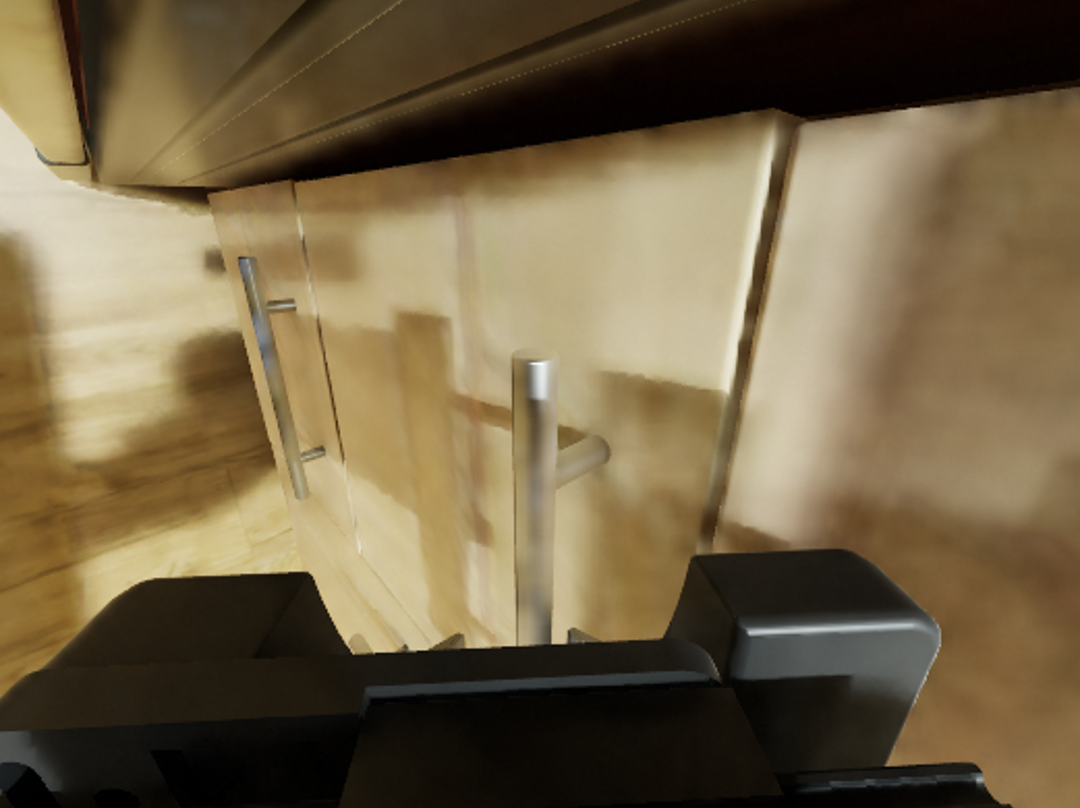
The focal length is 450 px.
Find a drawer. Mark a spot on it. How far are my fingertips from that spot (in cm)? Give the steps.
Where the fingertips would meet: at (516, 642), depth ≈ 14.8 cm
Drawer: at (299, 355), depth ≈ 37.5 cm
Ahead = object depth - fingertip depth = 37.5 - 14.8 = 22.7 cm
Right of the fingertips ≈ -18.5 cm
Down from the fingertips ≈ -11.8 cm
Distance = sqrt(ahead^2 + right^2 + down^2) = sqrt(22.7^2 + (-18.5)^2 + (-11.8)^2) = 31.6 cm
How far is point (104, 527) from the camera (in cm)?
61.4
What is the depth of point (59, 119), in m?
0.174
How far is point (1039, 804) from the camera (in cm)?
8.1
